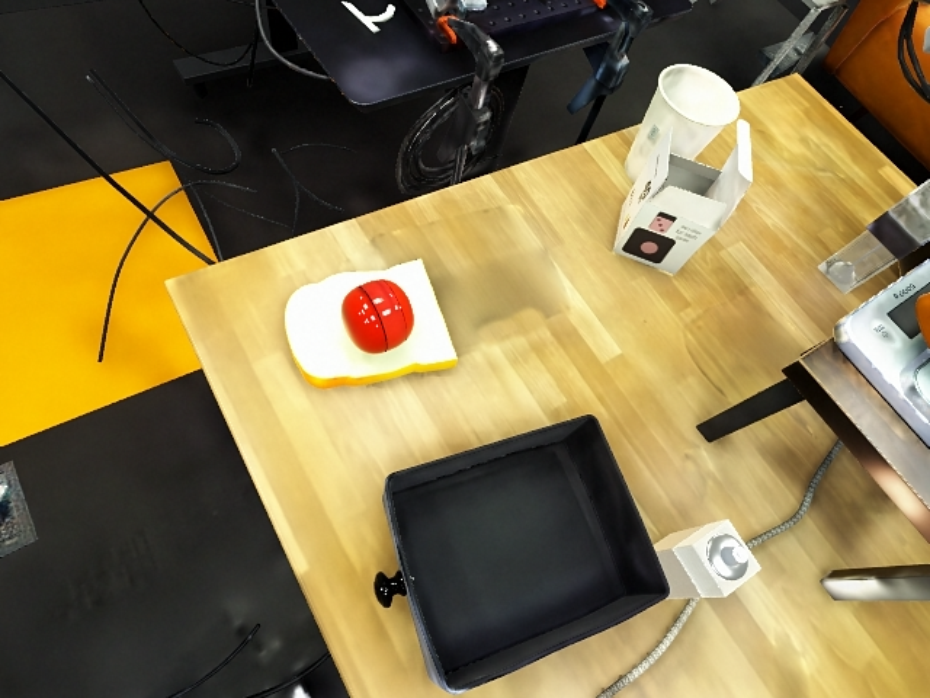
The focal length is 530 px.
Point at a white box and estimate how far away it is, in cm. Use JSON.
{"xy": [682, 197], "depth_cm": 48.6}
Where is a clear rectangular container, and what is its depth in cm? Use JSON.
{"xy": [852, 262], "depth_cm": 58.4}
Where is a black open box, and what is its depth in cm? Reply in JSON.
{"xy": [470, 566], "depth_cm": 39.4}
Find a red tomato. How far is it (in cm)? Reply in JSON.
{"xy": [390, 313], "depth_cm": 40.3}
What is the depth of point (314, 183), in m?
1.436
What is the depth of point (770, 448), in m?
0.498
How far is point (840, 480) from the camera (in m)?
0.497
